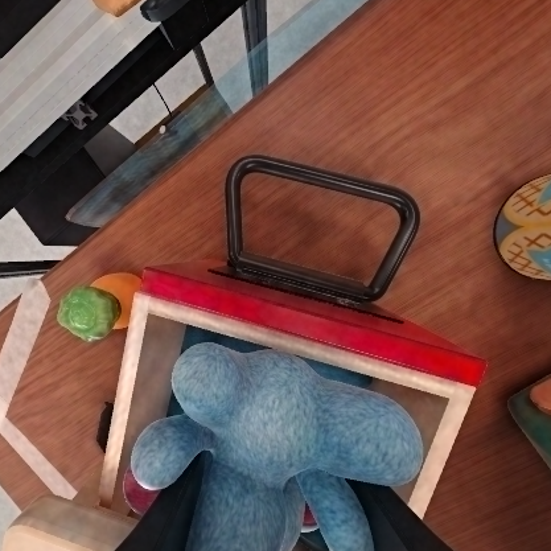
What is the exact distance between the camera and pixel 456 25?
0.139 metres

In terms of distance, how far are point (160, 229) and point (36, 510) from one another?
138 millimetres

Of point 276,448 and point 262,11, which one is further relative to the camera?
point 262,11

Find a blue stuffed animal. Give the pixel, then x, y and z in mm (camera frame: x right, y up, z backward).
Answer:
[263,473], at (-4, -47, -52)

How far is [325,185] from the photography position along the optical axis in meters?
0.112

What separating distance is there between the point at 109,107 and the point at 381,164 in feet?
0.689

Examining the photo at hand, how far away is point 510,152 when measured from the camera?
14.8cm

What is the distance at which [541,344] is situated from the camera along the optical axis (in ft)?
0.534

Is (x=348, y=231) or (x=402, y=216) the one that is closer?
(x=402, y=216)

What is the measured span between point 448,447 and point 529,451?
166 millimetres

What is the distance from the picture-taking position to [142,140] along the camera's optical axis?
58.9 centimetres

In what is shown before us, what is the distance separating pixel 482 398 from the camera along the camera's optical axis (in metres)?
0.166

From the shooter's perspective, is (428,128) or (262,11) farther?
(262,11)

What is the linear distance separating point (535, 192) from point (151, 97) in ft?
3.365

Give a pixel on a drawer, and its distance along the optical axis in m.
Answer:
(337, 328), 0.071 m

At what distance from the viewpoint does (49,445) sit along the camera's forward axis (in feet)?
0.532

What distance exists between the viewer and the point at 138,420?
3.19 inches

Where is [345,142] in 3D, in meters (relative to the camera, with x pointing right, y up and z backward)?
(0.041, 0.086, -0.144)

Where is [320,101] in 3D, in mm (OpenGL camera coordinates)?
(25, 111, -140)
